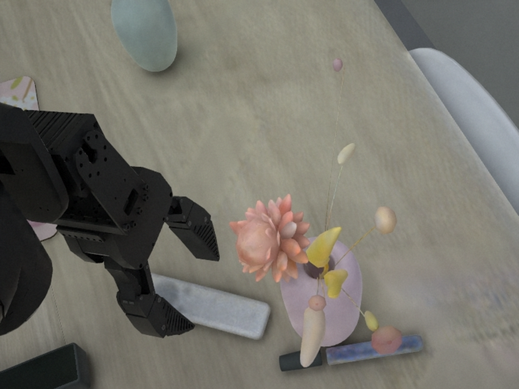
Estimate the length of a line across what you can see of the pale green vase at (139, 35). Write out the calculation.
True span ≈ 7.2 cm
Edge pixels: (117, 35), (176, 35)
Span in the image = 176 - 117 = 59 px
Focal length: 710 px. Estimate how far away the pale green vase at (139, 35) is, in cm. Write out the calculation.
Depth = focal length · true span / span in the image = 710 · 7.2 / 59 = 86.6 cm
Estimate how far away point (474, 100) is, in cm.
84.3
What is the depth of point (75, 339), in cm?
74.9
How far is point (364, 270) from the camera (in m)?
0.75
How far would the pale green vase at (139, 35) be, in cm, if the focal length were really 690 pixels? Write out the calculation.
Depth = focal length · true span / span in the image = 690 · 7.2 / 59 = 84.2 cm
